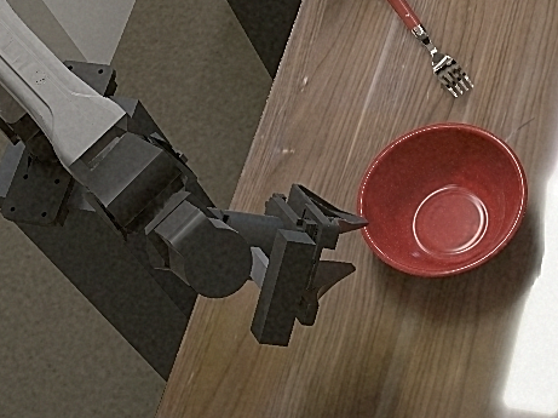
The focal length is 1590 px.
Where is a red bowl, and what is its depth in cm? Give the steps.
Pixel: (453, 212)
Edges: (381, 260), (502, 139)
Size in the image = sqrt((502 - 381)**2 + (260 - 139)**2) = 171 px
Real size ~ 16.3 cm
Distance from the camera = focal length * real size / size in the image = 1590 * 16.3 / 171 = 151.6 cm
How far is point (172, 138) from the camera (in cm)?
280.1
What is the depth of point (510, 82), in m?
1.605
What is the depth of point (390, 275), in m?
1.540
